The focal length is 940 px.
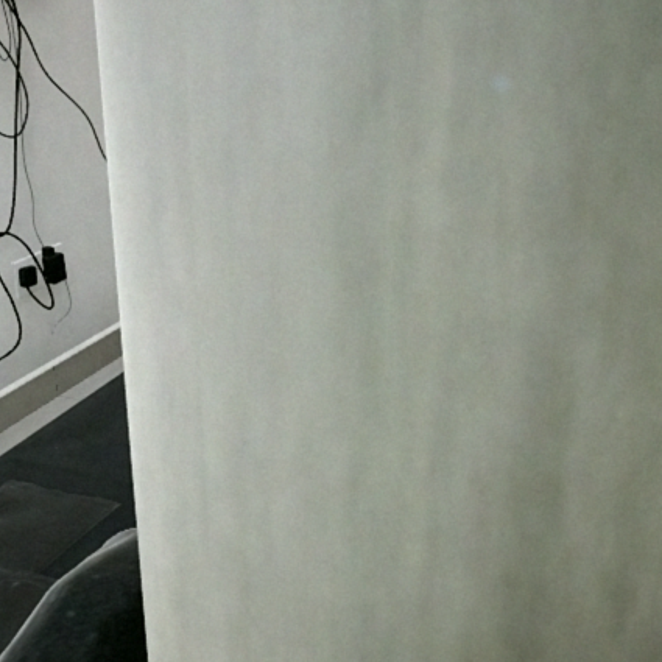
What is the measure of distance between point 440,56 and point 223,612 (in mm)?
27

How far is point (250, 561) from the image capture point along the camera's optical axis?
42mm

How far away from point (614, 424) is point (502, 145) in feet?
0.039

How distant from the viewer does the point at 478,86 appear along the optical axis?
1.23 inches

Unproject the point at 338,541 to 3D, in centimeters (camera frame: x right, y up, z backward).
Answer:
(0.0, -0.9, -3.9)

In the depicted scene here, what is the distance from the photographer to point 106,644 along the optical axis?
6.5 centimetres

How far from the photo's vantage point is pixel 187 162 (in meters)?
0.037

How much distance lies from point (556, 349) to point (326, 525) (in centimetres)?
1.2

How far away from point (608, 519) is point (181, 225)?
21mm

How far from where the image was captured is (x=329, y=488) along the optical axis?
38 mm

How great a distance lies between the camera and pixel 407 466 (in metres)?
0.037

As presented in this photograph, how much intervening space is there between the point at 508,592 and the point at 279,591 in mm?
10

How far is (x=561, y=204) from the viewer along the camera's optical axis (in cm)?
3.3

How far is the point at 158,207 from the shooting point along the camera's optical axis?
3.9 centimetres

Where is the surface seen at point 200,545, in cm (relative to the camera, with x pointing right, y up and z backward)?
(-0.6, -1.0, -4.4)

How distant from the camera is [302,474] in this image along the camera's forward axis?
0.126 ft

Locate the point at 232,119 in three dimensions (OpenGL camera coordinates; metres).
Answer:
(-0.004, 0.008, -0.035)
